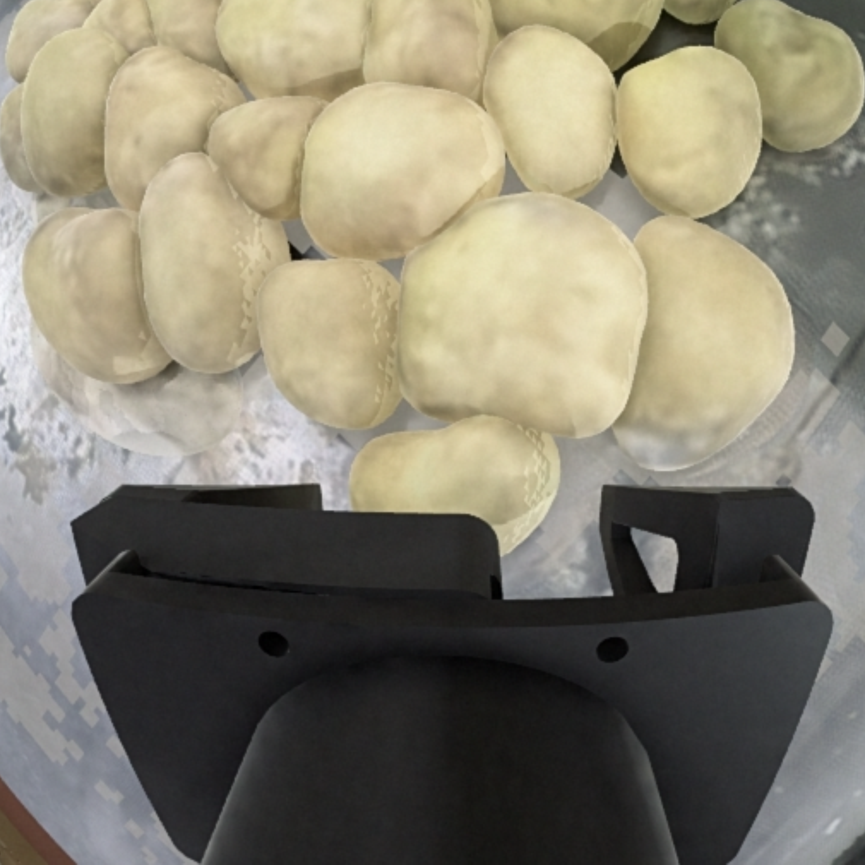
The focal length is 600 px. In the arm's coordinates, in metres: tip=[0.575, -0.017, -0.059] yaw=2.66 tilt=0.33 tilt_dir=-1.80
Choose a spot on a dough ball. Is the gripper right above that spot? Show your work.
Dough ball: pixel (453, 155)
Spot straight below the gripper: (471, 495)
Error right in the image ≈ 0.000 m
Error up in the image ≈ 0.100 m
Image right, in the arm's axes = (cos(yaw), sin(yaw)) = (cos(2.66), sin(2.66)) = (-0.886, 0.463)
Image up, in the arm's axes = (-sin(yaw), cos(yaw)) = (-0.463, -0.886)
Move = error right × image right + error up × image up = 0.000 × (-0.886, 0.463) + 0.100 × (-0.463, -0.886) = (-0.046, -0.089) m
Goal = tip + move = (0.575, -0.017) + (-0.046, -0.089) = (0.529, -0.106) m
Length of the move = √((-0.046)² + (-0.089)²) = 0.100 m
Lined up (within 0.02 m)? 0.100 ≥ 0.02, so no
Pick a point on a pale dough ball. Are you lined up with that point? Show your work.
Pale dough ball: pixel (77, 286)
Spot straight below the gripper: (471, 495)
Error right in the image ≈ -0.128 m
Error up in the image ≈ 0.067 m
Image right, in the arm's axes = (cos(yaw), sin(yaw)) = (cos(2.66), sin(2.66)) = (-0.886, 0.463)
Image up, in the arm's axes = (-sin(yaw), cos(yaw)) = (-0.463, -0.886)
Move = error right × image right + error up × image up = -0.128 × (-0.886, 0.463) + 0.067 × (-0.463, -0.886) = (0.082, -0.119) m
Goal = tip + move = (0.575, -0.017) + (0.082, -0.119) = (0.657, -0.136) m
Length of the move = √(0.082² + (-0.119)²) = 0.145 m
Lined up (within 0.02 m)? 0.145 ≥ 0.02, so no
